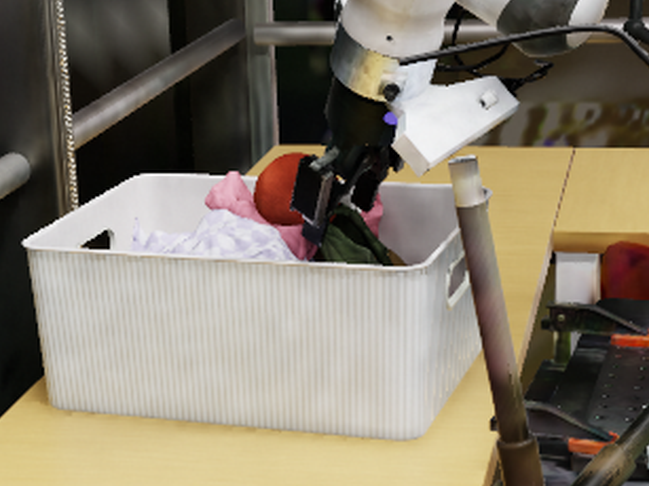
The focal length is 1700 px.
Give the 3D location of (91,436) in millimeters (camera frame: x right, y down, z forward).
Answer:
(-209, 174, 1523)

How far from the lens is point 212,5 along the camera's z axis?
8.923 ft

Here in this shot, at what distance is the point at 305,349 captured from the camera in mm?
1486

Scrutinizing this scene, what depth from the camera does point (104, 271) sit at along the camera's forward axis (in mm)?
1524

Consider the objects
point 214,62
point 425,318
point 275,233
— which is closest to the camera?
point 425,318

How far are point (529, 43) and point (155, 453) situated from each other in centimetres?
47.7

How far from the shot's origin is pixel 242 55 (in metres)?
2.733

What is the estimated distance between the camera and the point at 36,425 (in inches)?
61.10

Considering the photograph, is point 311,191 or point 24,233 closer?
point 311,191

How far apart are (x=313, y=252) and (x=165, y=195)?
0.862 ft

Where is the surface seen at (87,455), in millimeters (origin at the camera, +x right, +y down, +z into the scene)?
(-207, 186, 1481)

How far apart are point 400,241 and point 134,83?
0.606 m

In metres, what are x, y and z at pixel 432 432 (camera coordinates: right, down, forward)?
(0.095, 0.168, 1.508)

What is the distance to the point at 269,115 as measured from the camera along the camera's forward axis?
108.14 inches

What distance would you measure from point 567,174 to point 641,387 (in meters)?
0.918

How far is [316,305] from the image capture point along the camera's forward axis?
1469mm

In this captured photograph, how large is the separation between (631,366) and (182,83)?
1.351m

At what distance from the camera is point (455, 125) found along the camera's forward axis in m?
1.416

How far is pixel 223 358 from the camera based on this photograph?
1.514m

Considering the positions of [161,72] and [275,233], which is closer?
[275,233]

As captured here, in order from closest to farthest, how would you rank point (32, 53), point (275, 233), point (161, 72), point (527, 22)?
point (527, 22) → point (275, 233) → point (32, 53) → point (161, 72)

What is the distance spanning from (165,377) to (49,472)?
14.9cm

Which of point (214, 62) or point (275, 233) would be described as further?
point (214, 62)
